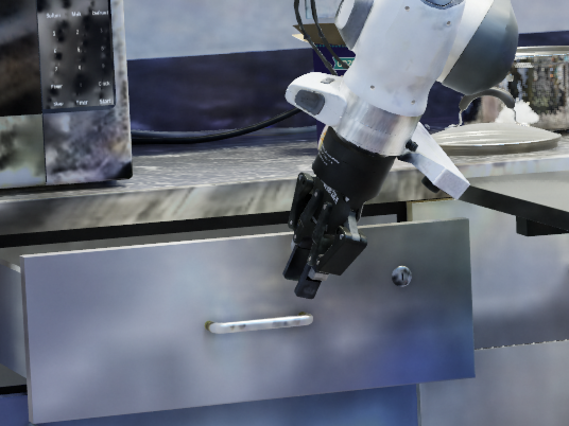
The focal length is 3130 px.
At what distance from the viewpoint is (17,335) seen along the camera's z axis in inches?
131.30

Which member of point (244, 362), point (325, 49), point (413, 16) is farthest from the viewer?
point (325, 49)

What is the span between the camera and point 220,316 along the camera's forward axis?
3222 millimetres

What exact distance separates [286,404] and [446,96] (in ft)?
2.539

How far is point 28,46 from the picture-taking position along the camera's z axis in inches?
132.30

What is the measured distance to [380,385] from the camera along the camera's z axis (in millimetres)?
3287

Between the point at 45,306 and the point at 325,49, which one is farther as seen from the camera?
the point at 325,49

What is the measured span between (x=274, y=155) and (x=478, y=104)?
0.260m

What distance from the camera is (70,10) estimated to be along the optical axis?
11.056ft

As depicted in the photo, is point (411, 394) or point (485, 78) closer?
point (485, 78)

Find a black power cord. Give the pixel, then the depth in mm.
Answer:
[253,128], 3892 mm

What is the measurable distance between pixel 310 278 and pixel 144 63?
855 millimetres

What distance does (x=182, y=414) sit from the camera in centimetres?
340.5

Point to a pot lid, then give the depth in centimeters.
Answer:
(542, 139), 357.2 centimeters

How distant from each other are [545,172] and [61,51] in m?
0.538

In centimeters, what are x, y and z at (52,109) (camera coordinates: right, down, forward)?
(-25.0, -11.2, 337.5)

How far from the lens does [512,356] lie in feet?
11.568

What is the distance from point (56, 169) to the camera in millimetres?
3383

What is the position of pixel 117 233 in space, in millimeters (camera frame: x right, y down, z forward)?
(-181, 22, 3382)
